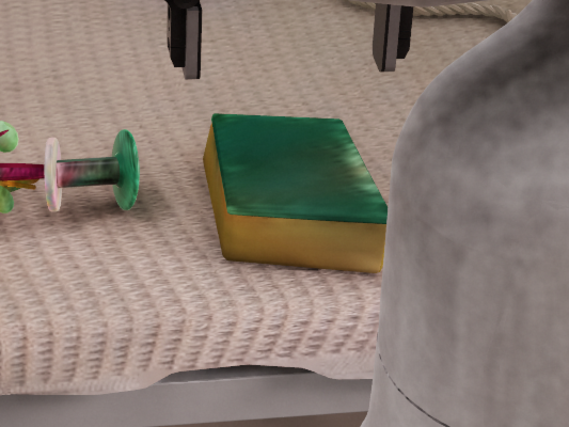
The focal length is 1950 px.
camera range to the colorful toy at [3, 178] - 0.915 m.
the point at [327, 17] depth - 1.135 m.
distance camera to the point at [416, 220] - 0.577 m.
depth reading for the point at [551, 5] - 0.598 m.
